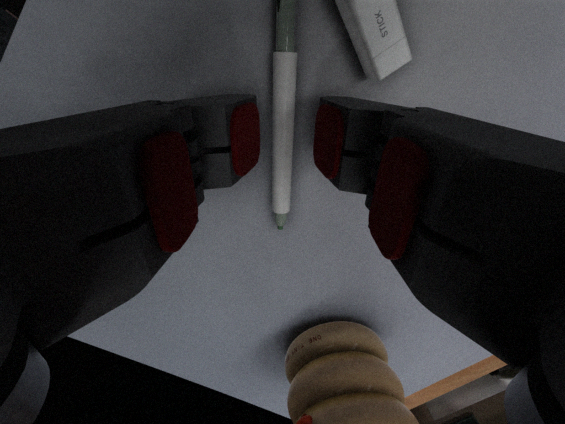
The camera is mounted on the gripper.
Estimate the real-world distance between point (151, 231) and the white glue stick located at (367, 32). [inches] Around 5.0 inches.
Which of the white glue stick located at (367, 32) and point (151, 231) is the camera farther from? The white glue stick located at (367, 32) is the more distant one.
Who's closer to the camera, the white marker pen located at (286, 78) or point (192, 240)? The white marker pen located at (286, 78), by the look of it.
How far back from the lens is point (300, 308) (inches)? The camera is 9.3 inches from point (300, 308).
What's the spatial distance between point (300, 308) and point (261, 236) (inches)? Estimated: 3.6 inches.
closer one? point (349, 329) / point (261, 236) That would be point (261, 236).
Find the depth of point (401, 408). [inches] Maybe 7.3 inches.
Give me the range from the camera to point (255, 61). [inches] I'd estimate 5.3 inches.
